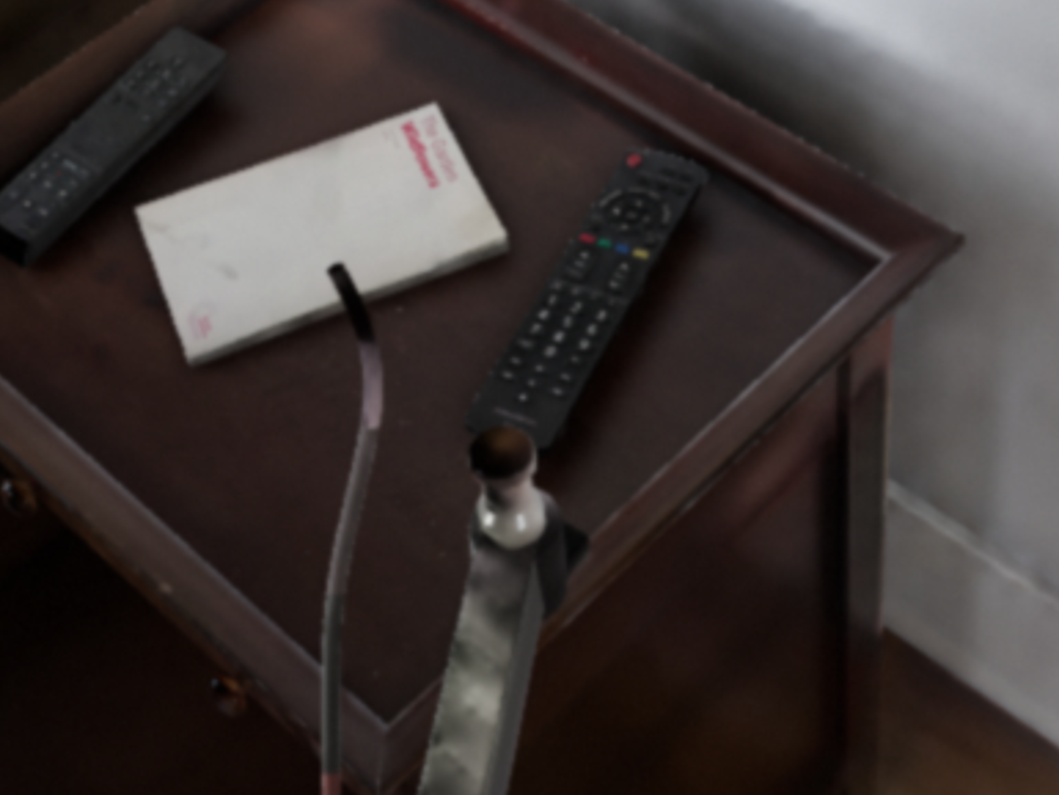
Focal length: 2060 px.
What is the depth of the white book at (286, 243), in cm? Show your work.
True size ≈ 18.8 cm
Edges: (162, 287), (475, 177)
Size in pixels = √((475 - 162)² + (287 - 177)²) = 332 px
Distance from the camera = focal length × true size / size in pixels = 2060 × 18.8 / 332 = 116.7 cm
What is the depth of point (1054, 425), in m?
1.378
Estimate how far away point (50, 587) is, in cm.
131.2
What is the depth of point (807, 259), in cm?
113.8
